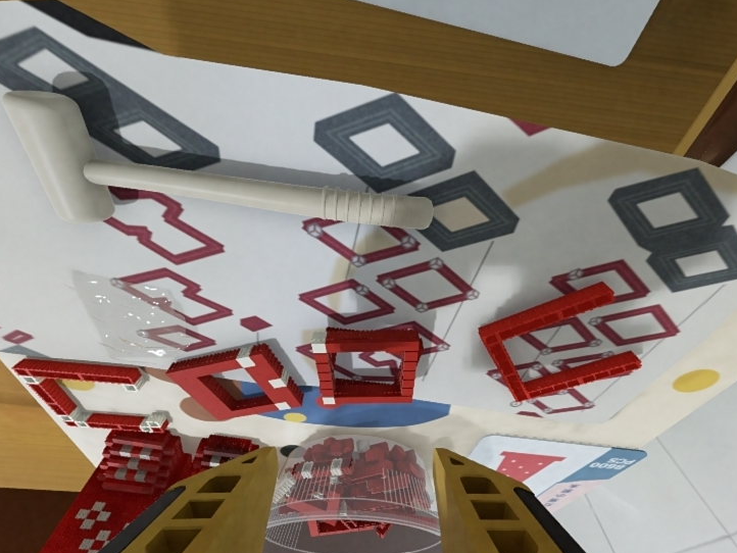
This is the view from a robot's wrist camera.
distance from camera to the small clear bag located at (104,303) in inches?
6 inches.
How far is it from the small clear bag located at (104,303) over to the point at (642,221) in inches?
11 inches.
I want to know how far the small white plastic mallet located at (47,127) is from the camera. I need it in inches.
4 inches.
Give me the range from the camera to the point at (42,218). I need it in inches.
5 inches.
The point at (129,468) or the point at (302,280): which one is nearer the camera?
The point at (302,280).
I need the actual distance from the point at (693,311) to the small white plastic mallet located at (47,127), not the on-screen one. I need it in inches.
12 inches.
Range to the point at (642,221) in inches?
5 inches.
